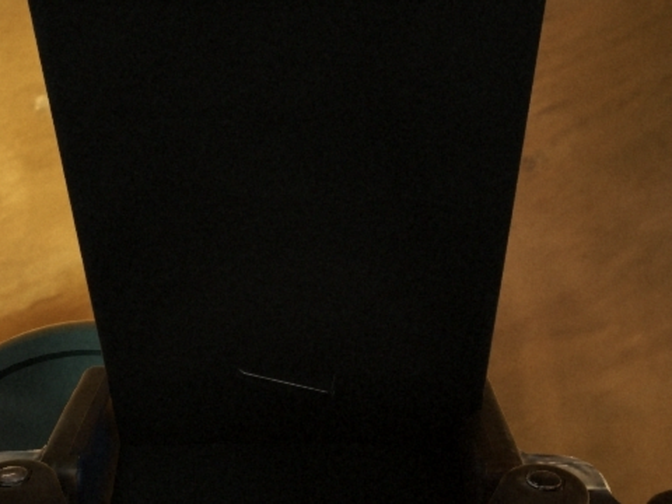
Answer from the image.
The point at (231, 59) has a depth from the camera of 11.6 cm.
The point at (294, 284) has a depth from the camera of 13.9 cm.
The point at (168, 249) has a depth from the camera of 13.5 cm.
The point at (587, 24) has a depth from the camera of 25.3 cm.
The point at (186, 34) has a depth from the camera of 11.4 cm.
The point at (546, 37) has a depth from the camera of 25.3 cm.
